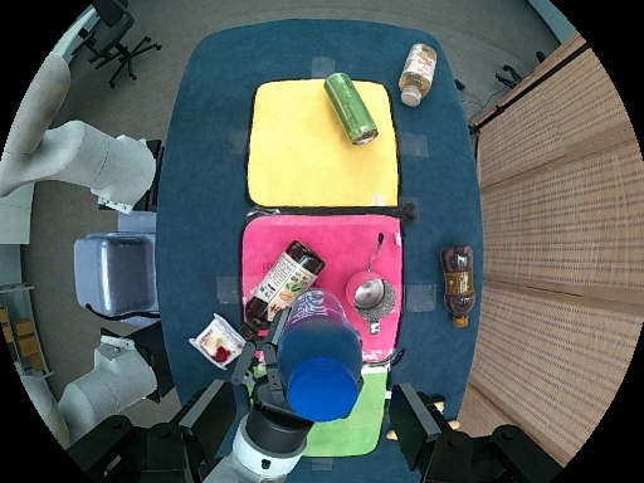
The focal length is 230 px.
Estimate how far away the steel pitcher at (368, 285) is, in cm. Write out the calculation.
Actual size ~ 7.5 cm
Endpoints: (345, 290), (388, 281)
Apparent size = sqrt((388 - 345)**2 + (290 - 281)**2) = 44 px
Depth = focal length * actual size / apparent size = 230 * 7.5 / 44 = 39.2 cm
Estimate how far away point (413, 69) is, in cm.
34.7
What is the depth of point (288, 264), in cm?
33.5
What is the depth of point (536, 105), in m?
0.539
